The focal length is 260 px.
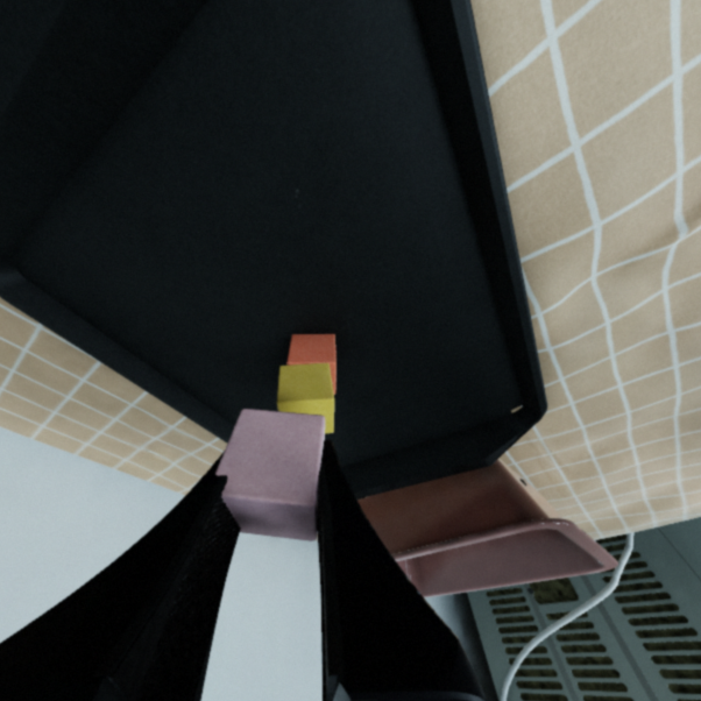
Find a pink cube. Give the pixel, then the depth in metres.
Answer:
(267,471), 0.084 metres

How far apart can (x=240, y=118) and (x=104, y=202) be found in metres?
0.09

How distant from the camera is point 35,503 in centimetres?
24.7

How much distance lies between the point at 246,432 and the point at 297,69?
6.28 inches

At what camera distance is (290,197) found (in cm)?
14.6

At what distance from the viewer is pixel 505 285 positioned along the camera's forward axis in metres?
0.19

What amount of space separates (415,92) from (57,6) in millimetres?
139

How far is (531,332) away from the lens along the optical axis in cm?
21.1

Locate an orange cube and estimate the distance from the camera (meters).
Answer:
(299, 345), 0.194 meters

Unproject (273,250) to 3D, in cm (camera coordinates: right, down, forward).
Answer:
(-5.3, -6.4, 16.3)

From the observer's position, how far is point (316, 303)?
0.622 ft

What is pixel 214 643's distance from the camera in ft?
1.04

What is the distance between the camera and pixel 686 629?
1.932ft

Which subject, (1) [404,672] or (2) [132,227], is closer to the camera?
(1) [404,672]

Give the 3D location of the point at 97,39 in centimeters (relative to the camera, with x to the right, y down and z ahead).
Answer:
(-9.9, -12.1, 8.9)

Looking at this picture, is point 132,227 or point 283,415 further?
point 132,227

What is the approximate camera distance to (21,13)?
0.251 ft

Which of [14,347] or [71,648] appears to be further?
[14,347]

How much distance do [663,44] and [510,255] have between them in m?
0.09
